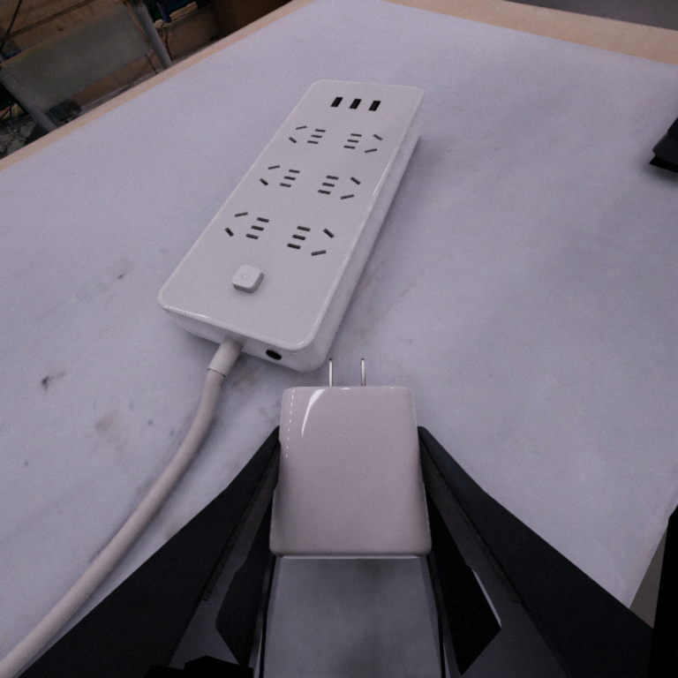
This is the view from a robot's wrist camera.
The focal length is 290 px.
[request] how far r the fingers from the white power strip near column 306, row 219
(A) 16.4 centimeters
(B) 11.6 centimeters
[reply] B
